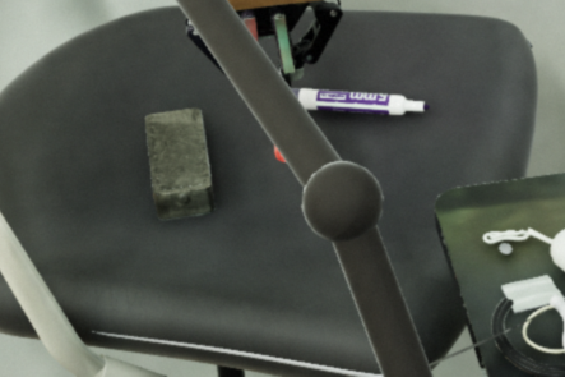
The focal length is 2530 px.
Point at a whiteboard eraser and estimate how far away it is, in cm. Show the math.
Position in the image: (184, 128)
Edges: (150, 168), (209, 160)
Size in pixels = √((209 − 150)² + (168 − 160)²) = 60 px
Actual size ≈ 5.0 cm
Depth = focal length × actual size ÷ size in pixels = 2530 × 5.0 ÷ 60 = 210.8 cm
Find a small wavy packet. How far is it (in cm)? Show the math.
Position in the image: (524, 295)
Edges: (510, 299), (555, 287)
Size in pixels = √((555 − 510)² + (299 − 287)²) = 47 px
Actual size ≈ 3.6 cm
Depth = focal length × actual size ÷ size in pixels = 2530 × 3.6 ÷ 47 = 193.8 cm
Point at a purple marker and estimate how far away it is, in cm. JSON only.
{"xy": [403, 105], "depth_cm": 222.3}
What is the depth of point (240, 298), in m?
2.02
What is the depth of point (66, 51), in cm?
238.0
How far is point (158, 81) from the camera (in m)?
2.31
